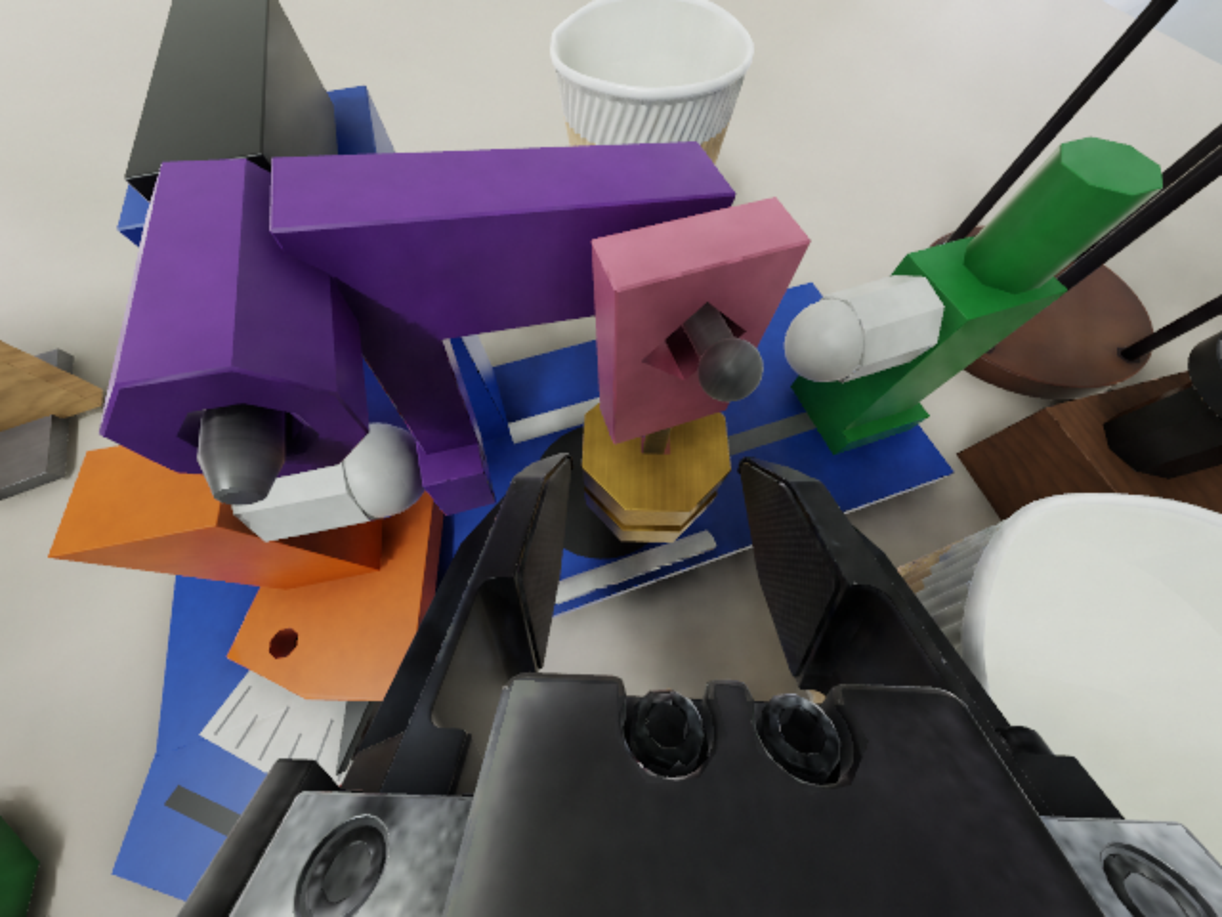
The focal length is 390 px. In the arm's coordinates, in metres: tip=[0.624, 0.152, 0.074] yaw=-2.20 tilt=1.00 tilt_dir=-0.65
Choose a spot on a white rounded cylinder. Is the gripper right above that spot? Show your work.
White rounded cylinder: pixel (875, 325)
Where the gripper would land: (657, 477)
Offset right in the picture ≈ 0.048 m
Offset up in the picture ≈ 0.025 m
Picture right, in the arm's axes = (cos(yaw), sin(yaw)) = (cos(-2.20), sin(-2.20)) = (-0.589, -0.808)
Picture up, in the arm's axes = (-sin(yaw), cos(yaw)) = (0.808, -0.589)
Move = offset right · picture right + offset up · picture up = 0.048 · (-0.589, -0.808) + 0.025 · (0.808, -0.589) = (-0.008, -0.054) m
New position = tip + move = (0.624, 0.152) + (-0.008, -0.054) = (0.616, 0.098) m
Length of the move = √((-0.008)² + (-0.054)²) = 0.055 m
Lined up (within 0.02 m)? 0.055 ≥ 0.02, so no
